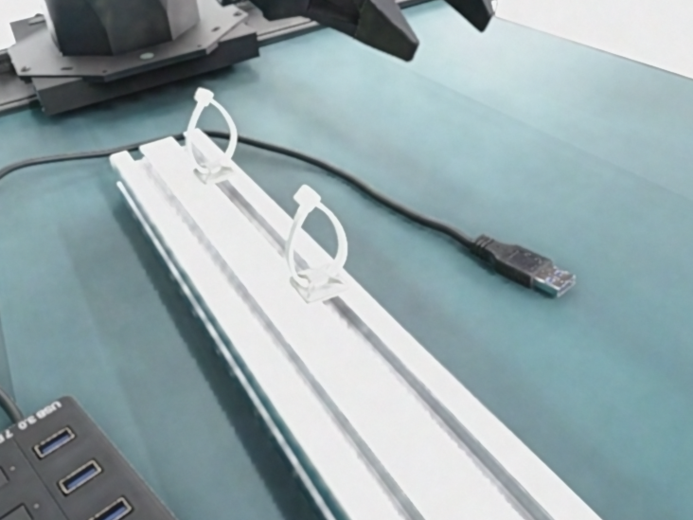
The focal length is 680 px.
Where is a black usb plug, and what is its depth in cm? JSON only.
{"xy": [514, 267], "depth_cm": 30.7}
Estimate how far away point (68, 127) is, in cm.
54.4
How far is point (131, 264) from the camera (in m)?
0.370
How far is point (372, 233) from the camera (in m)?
0.361
